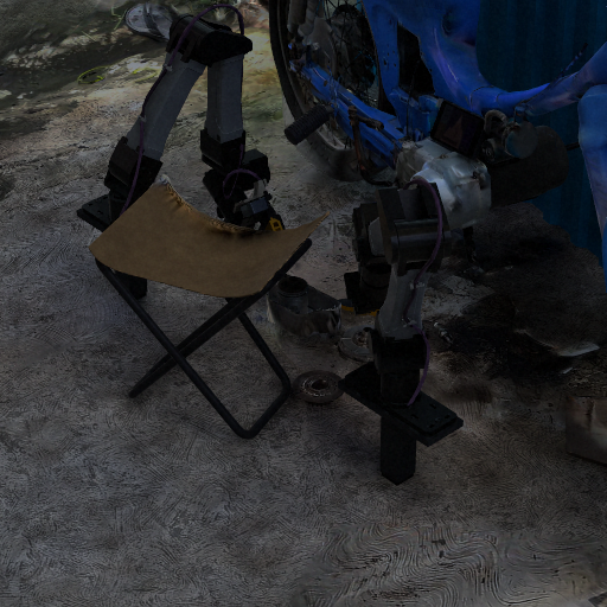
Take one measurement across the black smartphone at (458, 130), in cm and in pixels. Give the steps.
Physical span ≈ 7.4 cm
Edge pixels: (450, 148), (468, 110)
Span in pixels = √((468 - 450)² + (148 - 110)²) = 42 px
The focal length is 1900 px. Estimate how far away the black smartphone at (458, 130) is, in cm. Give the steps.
Distance from the camera = focal length × physical span / span in pixels = 1900 × 7.4 / 42 = 334.8 cm
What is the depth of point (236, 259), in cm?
324.3
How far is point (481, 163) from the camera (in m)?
3.271
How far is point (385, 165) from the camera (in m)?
3.699
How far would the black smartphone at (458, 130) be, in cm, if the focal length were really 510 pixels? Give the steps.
Distance from the camera = focal length × physical span / span in pixels = 510 × 7.4 / 42 = 89.9 cm
